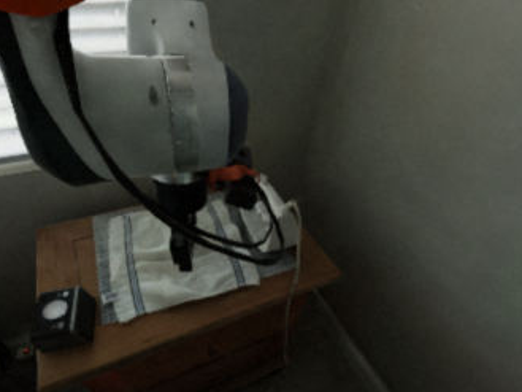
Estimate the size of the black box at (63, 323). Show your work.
Actual size ~ 10.7 cm
Edges: (58, 290), (68, 348)
Size in pixels = sqrt((68 - 58)**2 + (348 - 290)**2) = 59 px
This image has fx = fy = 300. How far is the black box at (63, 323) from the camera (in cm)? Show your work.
Depth = focal length * actual size / size in pixels = 300 * 10.7 / 59 = 54.4 cm
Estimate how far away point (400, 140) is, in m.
0.767
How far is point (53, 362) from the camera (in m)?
0.529
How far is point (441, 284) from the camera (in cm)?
76.7
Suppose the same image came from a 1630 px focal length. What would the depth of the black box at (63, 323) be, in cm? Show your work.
Depth = focal length * actual size / size in pixels = 1630 * 10.7 / 59 = 295.6 cm
